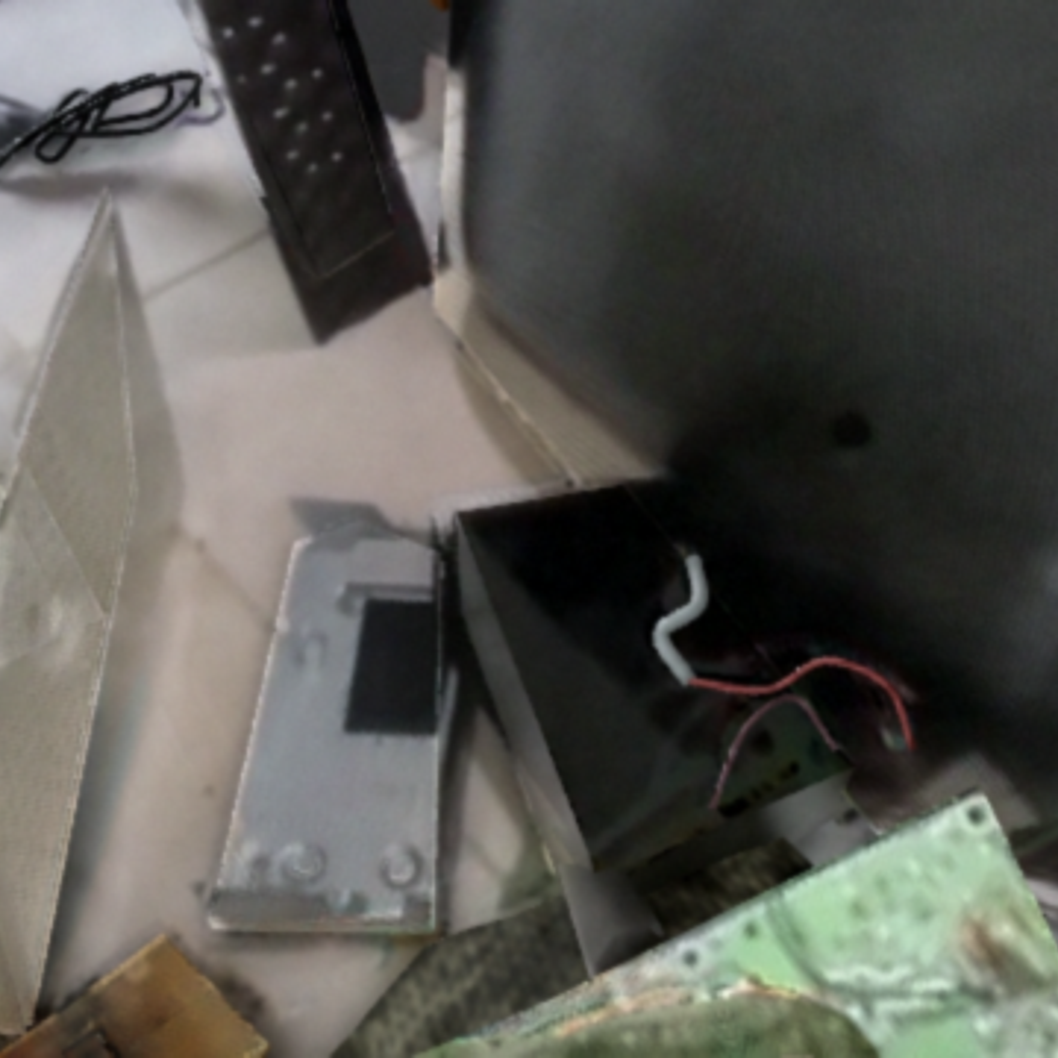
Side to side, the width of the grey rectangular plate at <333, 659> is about 2.8 inches.
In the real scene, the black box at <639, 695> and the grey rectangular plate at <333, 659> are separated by 5.5 inches, point to point.
